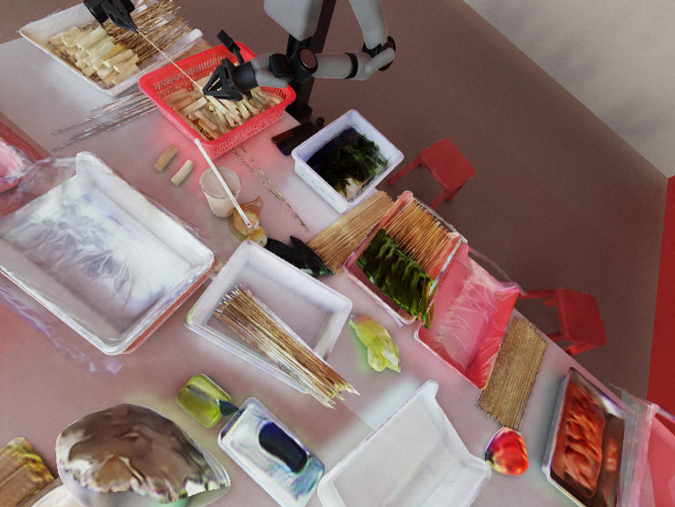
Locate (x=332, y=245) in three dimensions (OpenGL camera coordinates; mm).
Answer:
(-14, 25, -884)

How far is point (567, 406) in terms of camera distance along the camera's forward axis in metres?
0.92

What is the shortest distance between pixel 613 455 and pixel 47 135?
1832 mm

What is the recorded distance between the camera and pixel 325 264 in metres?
0.86

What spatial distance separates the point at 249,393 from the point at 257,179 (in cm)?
59.1

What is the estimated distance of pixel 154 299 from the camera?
25.92 inches

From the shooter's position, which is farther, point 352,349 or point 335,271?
point 335,271

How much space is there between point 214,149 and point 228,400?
63.8cm

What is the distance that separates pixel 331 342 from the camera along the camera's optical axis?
69.3cm

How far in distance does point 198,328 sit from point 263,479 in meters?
0.33

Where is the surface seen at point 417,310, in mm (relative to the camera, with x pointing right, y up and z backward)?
(226, -160, -832)

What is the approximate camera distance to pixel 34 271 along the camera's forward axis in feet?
1.93

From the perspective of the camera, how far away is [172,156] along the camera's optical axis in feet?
2.73

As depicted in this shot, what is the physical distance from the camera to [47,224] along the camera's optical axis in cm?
64.5

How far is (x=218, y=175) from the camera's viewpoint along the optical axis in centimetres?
71.1

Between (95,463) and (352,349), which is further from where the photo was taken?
(352,349)

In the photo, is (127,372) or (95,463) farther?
(127,372)
